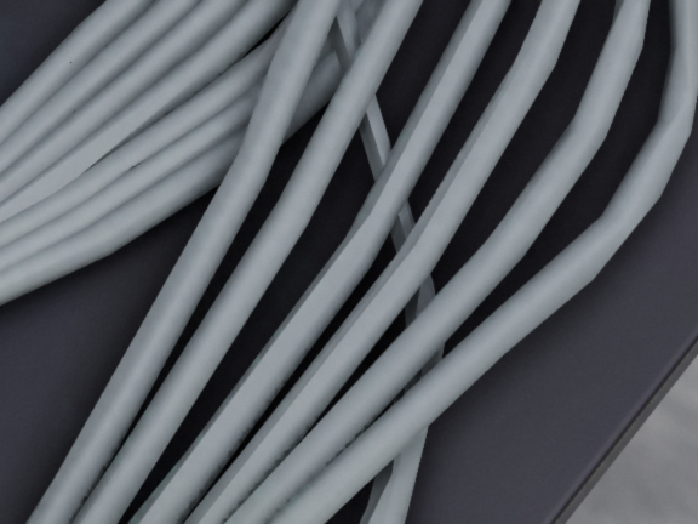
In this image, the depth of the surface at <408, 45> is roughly 39.7 centimetres.
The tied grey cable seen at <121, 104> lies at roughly 38.7 centimetres from the camera.
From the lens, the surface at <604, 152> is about 39.1 centimetres away.
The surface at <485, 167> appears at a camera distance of 37.1 centimetres.
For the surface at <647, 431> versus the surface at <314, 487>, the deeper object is the surface at <647, 431>.
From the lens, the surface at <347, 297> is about 37.2 centimetres away.
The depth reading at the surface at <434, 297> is 36.7 centimetres.
